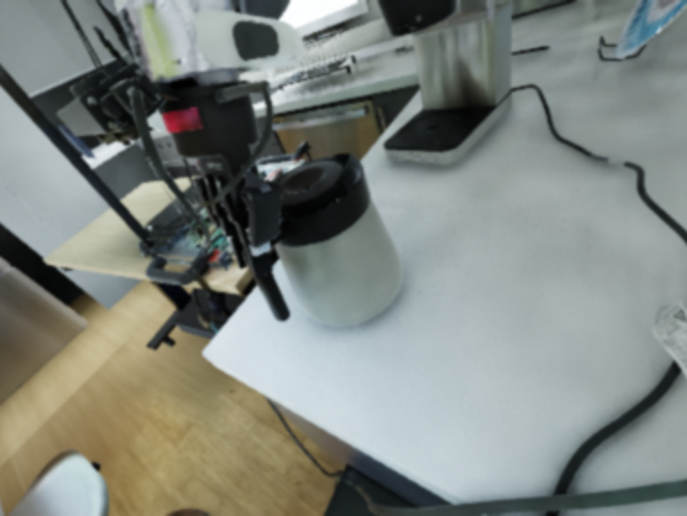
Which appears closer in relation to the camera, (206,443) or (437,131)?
(437,131)

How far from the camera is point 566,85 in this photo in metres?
0.713

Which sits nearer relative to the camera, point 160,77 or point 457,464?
point 160,77

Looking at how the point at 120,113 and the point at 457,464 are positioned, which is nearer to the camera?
the point at 120,113

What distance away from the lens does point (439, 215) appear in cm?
52.9

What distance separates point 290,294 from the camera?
19.72 inches

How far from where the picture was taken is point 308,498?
3.605 feet

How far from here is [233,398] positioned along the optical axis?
1.479 meters

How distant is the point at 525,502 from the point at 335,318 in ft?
0.773

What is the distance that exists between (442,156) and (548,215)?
0.222 metres

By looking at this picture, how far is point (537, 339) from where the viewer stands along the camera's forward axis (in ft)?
1.112

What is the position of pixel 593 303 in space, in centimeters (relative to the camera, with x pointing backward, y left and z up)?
(-35.0, -25.6, -4.7)

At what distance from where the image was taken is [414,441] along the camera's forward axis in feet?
0.992

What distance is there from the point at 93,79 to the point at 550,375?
0.417m

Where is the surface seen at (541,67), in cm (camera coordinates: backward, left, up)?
(-82.2, -48.0, 46.9)

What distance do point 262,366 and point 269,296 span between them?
0.120m

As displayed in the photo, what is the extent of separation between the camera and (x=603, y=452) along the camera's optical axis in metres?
0.261

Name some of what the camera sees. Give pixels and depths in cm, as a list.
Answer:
- coffee pot [317, 262]: 35.0 cm
- blue patterned round plate [652, 18]: 66.3 cm
